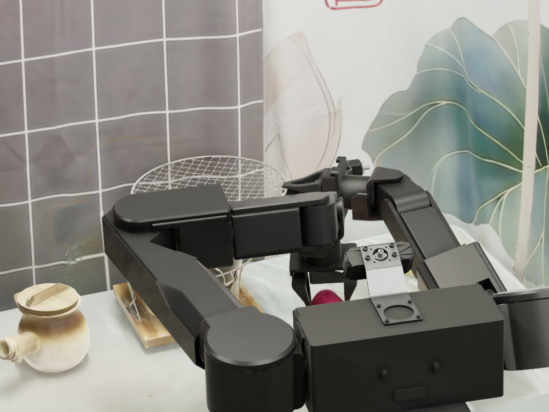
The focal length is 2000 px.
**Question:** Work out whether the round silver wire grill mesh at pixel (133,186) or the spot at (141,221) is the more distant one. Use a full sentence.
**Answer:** Between the spot at (141,221) and the round silver wire grill mesh at pixel (133,186), the one that lies farther from the camera is the round silver wire grill mesh at pixel (133,186).

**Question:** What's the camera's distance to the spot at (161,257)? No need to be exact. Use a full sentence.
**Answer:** Judging by eye, the spot at (161,257) is 9 ft from the camera.

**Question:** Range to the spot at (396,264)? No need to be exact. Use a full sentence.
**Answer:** From the viewpoint of this photo, the spot at (396,264) is 9 ft away.

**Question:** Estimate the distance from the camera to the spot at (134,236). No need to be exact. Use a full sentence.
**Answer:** The depth at the spot at (134,236) is 9 ft.

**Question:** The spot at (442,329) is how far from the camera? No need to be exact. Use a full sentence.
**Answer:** Measured from the camera, the spot at (442,329) is 8 ft away.

